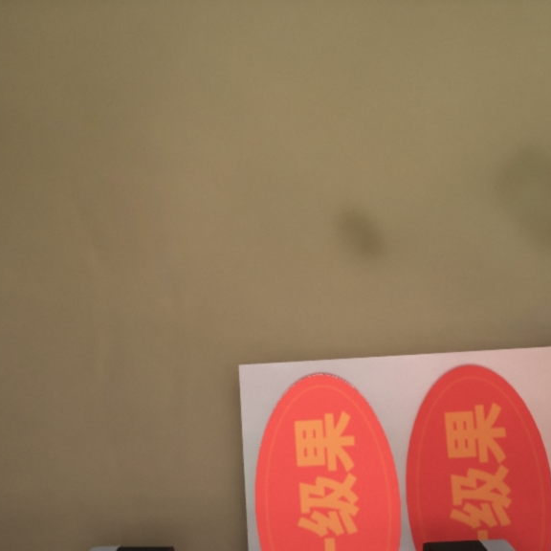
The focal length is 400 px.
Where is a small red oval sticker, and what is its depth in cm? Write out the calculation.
Location: (320, 490)
Opposite edges: (257, 462), (393, 462)
Size in the image = 393 - 257 = 136 px
Real size: about 3.2 cm
Distance from the camera = focal length * real size / size in the image = 400 * 3.2 / 136 = 9.4 cm
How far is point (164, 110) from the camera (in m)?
0.103
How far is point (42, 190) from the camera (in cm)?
10.2
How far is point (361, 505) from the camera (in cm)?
9.2
